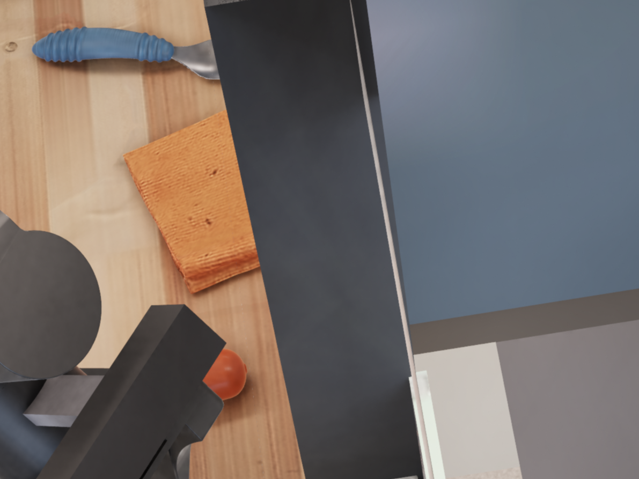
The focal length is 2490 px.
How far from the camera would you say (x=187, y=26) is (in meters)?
1.440

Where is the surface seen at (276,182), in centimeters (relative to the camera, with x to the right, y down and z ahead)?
(-1.8, -2.4, 102.2)

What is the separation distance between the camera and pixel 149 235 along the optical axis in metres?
1.356

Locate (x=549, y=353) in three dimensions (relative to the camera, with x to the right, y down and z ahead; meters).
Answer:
(0.175, 0.087, 1.894)

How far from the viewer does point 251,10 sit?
936 millimetres

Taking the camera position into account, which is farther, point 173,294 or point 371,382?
point 173,294

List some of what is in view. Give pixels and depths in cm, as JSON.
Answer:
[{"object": "spoon", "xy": [150, 46], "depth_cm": 141.4}]

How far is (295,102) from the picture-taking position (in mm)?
982

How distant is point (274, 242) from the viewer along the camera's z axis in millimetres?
1056

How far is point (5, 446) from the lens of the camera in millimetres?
1021

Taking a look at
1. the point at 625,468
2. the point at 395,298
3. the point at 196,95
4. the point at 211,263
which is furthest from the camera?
the point at 625,468

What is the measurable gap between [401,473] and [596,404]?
0.660 metres

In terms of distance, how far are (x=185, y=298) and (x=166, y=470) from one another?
250mm

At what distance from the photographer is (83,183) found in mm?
1382

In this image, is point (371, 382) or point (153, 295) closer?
point (371, 382)

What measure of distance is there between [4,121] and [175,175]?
0.115 metres

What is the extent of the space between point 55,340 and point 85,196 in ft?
1.412

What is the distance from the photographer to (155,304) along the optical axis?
4.361 feet
